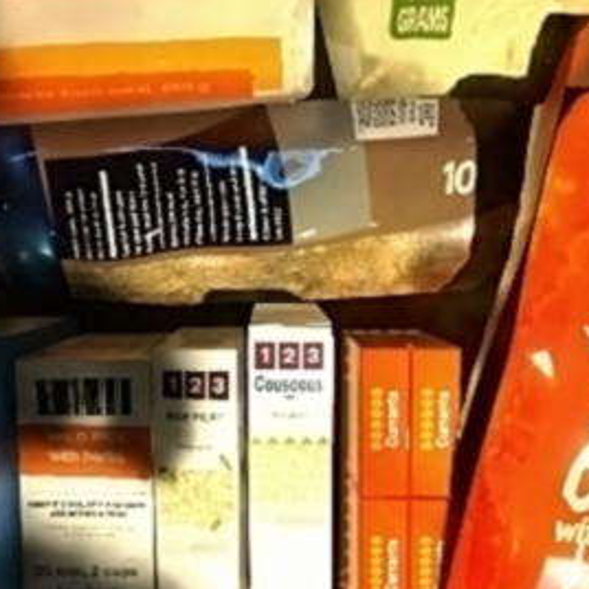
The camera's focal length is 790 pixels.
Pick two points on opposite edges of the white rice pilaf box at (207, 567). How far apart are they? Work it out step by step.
Real size ≈ 3.2 cm
Edge pixels: (156, 569), (245, 567)
Apparent size = sqrt((245 - 156)^2 + (569 - 567)^2) = 89 px
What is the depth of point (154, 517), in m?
0.267
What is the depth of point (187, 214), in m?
0.267
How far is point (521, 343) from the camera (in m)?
0.253
